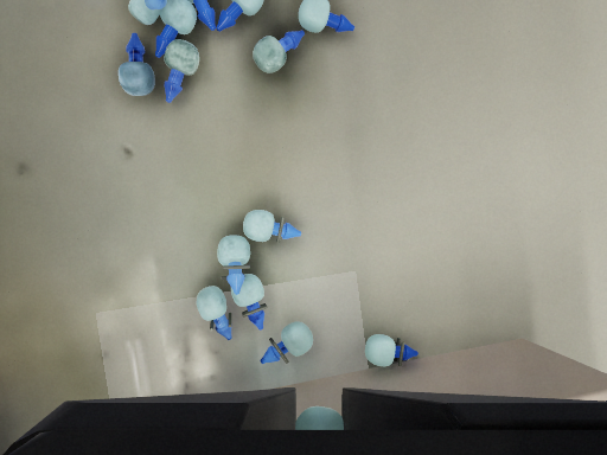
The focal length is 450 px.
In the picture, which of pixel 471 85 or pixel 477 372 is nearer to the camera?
pixel 477 372

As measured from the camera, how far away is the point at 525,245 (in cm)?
20.4

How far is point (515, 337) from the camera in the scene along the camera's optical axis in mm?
204

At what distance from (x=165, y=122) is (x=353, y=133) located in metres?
0.077

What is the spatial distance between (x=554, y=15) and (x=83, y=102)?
0.206 metres

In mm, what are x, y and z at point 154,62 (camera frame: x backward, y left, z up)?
(-175, 58, 65)

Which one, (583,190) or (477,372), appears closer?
(477,372)

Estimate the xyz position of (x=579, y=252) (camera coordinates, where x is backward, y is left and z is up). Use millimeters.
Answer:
(-208, -128, -12)

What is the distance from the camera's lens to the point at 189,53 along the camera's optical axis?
16.7 cm

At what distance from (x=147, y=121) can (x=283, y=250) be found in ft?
0.245

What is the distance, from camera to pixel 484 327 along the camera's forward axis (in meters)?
0.201

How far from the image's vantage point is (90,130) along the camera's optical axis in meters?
0.172

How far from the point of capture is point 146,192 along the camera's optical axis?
176mm

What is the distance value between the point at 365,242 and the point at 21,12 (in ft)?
0.525

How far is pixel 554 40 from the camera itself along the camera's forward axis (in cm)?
20.3

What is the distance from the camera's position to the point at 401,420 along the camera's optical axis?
0.177ft
